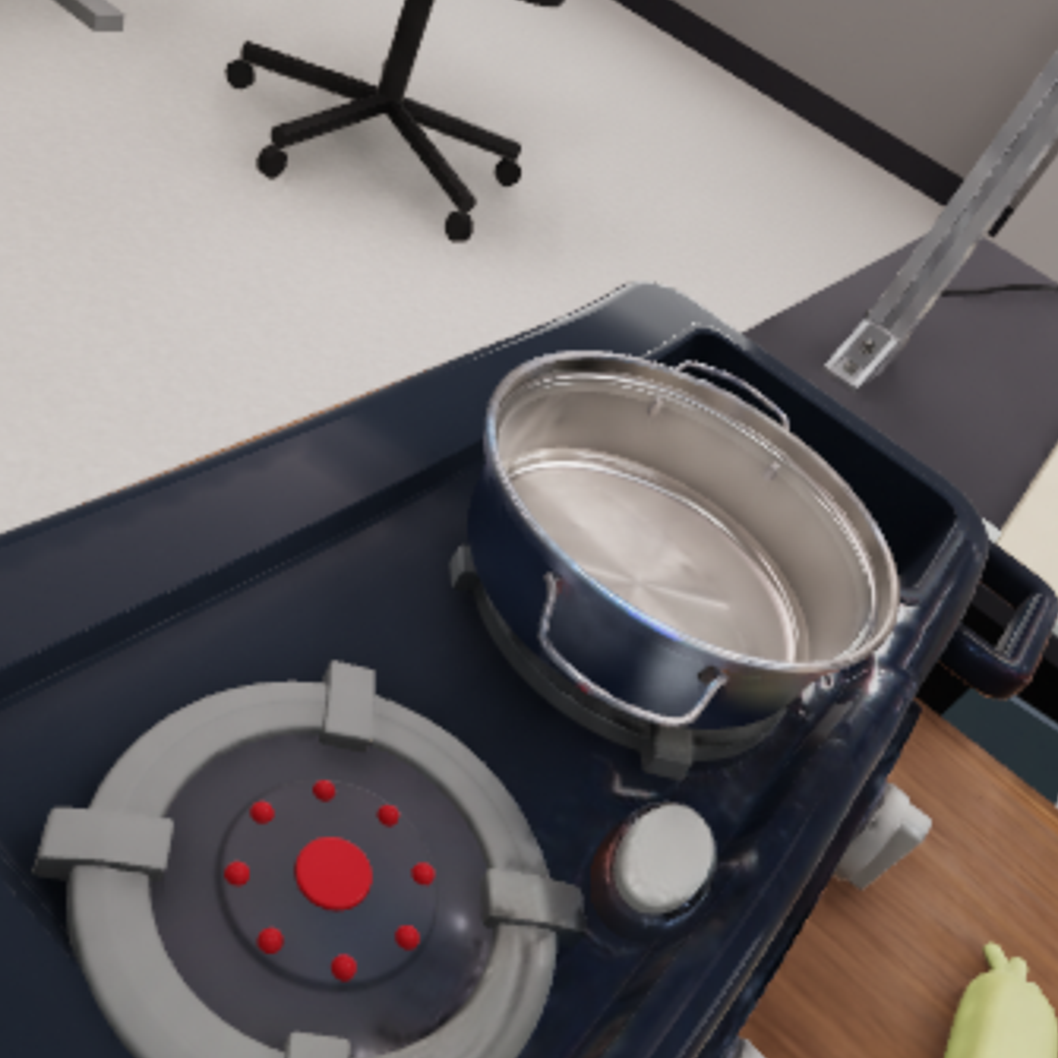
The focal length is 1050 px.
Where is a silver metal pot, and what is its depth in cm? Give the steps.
Position in the image: (718, 617)
Edges: (512, 369), (801, 694)
Size in pixels = √((801 - 512)² + (694 - 369)²) = 435 px
Actual size ≈ 9.6 cm
Depth = focal length · actual size / size in pixels = 1050 · 9.6 / 435 = 23.2 cm
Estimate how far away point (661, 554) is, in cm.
25.9
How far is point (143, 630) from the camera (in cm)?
20.0
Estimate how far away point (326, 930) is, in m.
0.17
